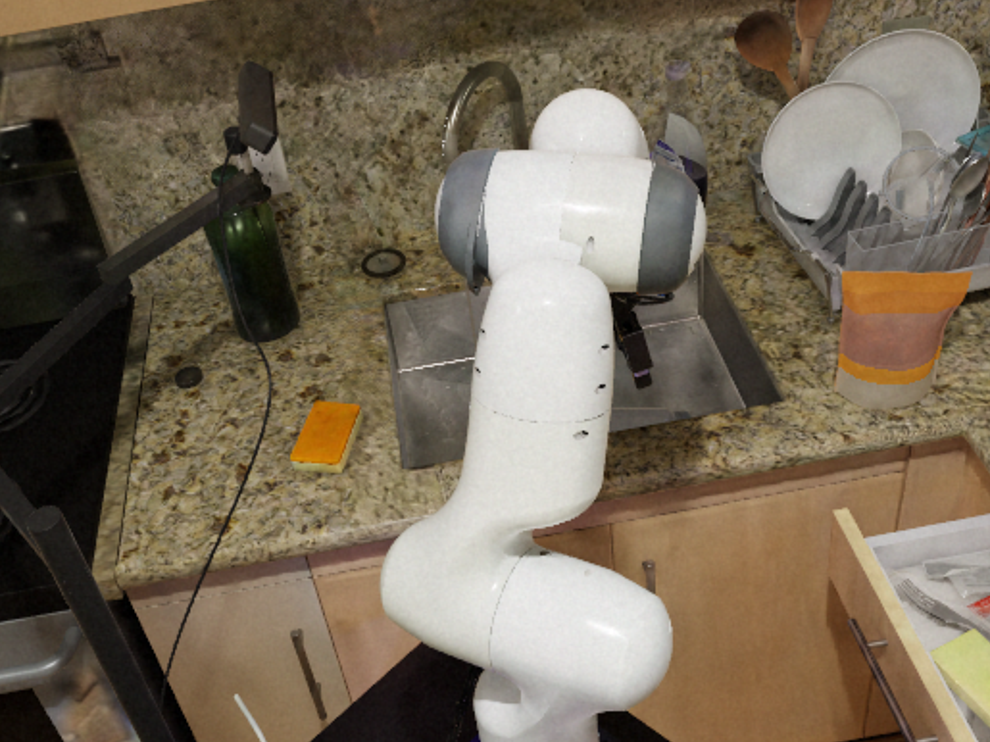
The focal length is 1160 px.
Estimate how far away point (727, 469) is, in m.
1.476
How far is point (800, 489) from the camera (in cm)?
156.6
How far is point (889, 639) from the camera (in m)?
1.327
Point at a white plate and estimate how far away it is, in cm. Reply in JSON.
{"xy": [871, 131], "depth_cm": 172.8}
